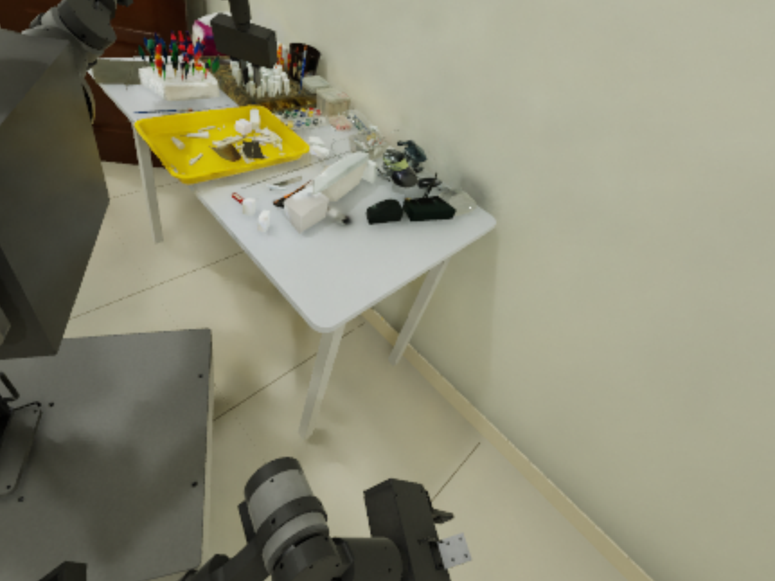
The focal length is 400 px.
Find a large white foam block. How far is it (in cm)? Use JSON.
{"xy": [337, 184], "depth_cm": 93.1}
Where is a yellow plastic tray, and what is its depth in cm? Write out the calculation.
Location: (162, 128)
Edge pixels: (154, 153), (298, 135)
Apparent size = sqrt((298 - 154)^2 + (153 - 135)^2) = 145 px
True size ≈ 35.5 cm
Distance from the camera = focal length * true size / apparent size = 400 * 35.5 / 145 = 97.9 cm
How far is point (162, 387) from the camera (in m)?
0.983
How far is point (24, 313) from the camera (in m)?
0.398
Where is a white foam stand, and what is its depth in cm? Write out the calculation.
Location: (177, 87)
Edge pixels: (175, 37), (180, 100)
Apparent size = sqrt((180 - 175)^2 + (100 - 37)^2) = 63 px
True size ≈ 18.3 cm
Distance from the camera = focal length * true size / apparent size = 400 * 18.3 / 63 = 116.2 cm
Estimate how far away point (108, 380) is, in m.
0.967
